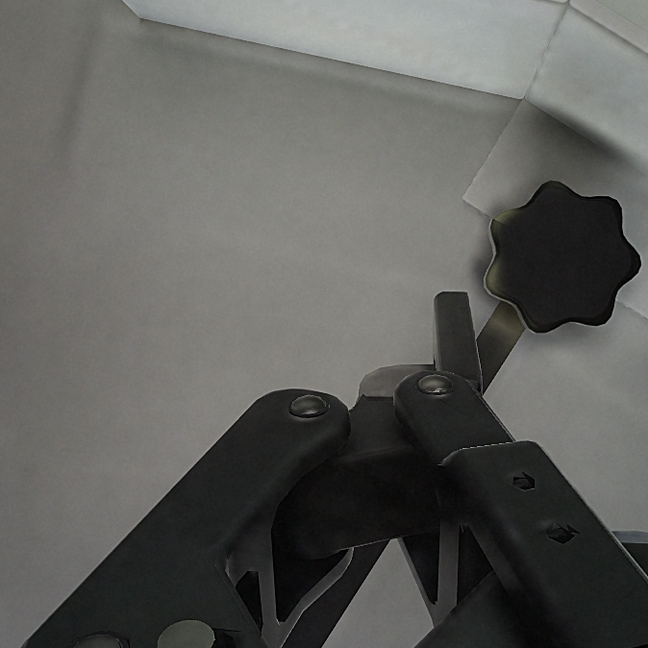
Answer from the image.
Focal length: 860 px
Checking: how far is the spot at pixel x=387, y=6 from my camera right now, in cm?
15.6 centimetres
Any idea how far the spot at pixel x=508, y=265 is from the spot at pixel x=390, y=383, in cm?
5.8 centimetres
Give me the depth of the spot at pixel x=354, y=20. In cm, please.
16.8 centimetres
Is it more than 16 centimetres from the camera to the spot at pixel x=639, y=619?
nope
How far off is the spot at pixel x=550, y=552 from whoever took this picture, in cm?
8.2 centimetres
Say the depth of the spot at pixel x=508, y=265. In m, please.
0.181 metres
